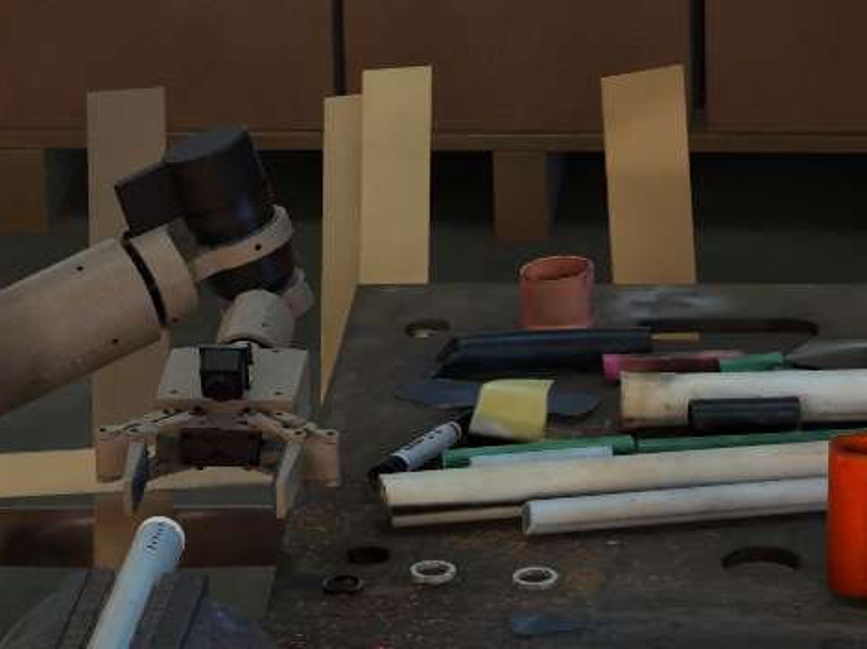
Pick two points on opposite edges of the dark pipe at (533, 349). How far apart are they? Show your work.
Actual size: about 14.5 cm
Edge pixels: (437, 355), (652, 342)
Size in the image = sqrt((652 - 437)^2 + (355 - 342)^2) = 215 px
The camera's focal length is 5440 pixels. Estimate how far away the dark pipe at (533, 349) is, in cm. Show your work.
Distance = focal length * actual size / size in the image = 5440 * 14.5 / 215 = 366.9 cm
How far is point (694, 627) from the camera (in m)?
3.243
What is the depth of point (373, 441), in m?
3.544
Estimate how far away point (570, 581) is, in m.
3.316
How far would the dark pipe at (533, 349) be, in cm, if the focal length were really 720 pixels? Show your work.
Distance = focal length * actual size / size in the image = 720 * 14.5 / 215 = 48.6 cm
